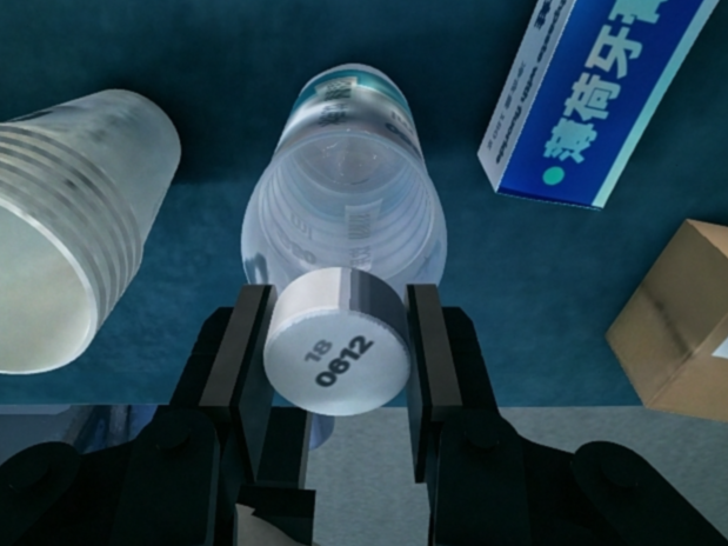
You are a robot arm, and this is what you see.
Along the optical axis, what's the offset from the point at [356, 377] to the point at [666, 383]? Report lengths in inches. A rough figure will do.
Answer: About 6 inches further away.
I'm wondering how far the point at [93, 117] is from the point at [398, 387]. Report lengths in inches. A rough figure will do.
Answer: Somewhere around 6 inches.
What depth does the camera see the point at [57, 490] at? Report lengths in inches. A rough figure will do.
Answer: Its depth is about 3 inches.
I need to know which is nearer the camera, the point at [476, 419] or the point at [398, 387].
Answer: The point at [476, 419] is closer to the camera.
